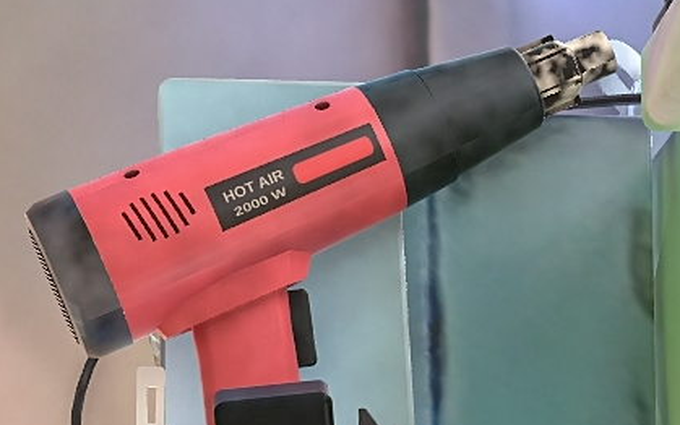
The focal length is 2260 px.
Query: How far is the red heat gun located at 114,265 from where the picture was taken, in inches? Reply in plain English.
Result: 36.8 in from the camera.
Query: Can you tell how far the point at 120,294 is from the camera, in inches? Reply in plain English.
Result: 36.9 in, roughly.
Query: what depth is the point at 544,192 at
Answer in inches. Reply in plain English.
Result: Its depth is about 40.6 in.
